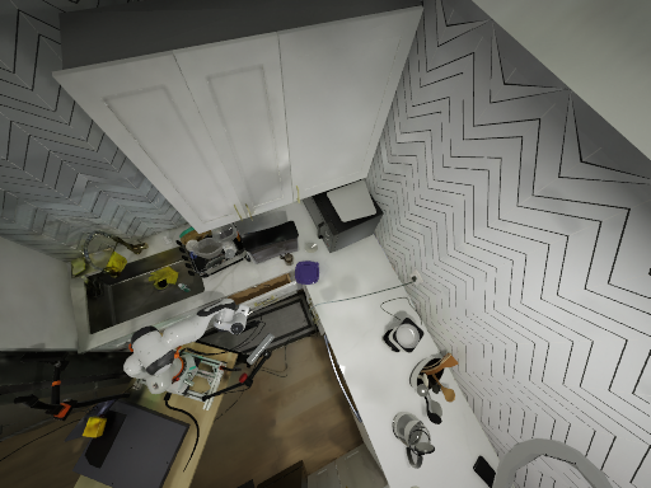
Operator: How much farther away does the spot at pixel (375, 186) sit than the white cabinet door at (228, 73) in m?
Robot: 0.87m
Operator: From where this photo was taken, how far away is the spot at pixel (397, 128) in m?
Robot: 1.25m
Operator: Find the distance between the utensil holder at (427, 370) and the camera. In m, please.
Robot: 1.54m
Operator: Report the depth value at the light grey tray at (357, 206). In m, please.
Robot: 1.64m
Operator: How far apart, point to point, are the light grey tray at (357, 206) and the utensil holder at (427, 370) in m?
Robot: 1.10m
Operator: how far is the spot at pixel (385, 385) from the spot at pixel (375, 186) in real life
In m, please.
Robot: 1.26m
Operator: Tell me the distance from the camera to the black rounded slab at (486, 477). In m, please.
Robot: 1.40m
